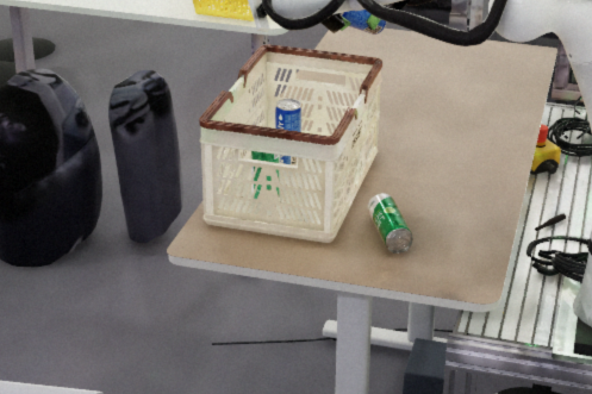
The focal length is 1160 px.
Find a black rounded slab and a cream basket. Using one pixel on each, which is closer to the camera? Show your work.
Black rounded slab: pixel (142, 168), depth: about 358.0 cm
Cream basket: pixel (307, 212), depth: about 216.1 cm
Depths: 216.1 < 358.0
Closer: cream basket
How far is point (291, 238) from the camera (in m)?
2.09
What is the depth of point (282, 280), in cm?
199.5
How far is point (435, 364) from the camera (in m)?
3.07
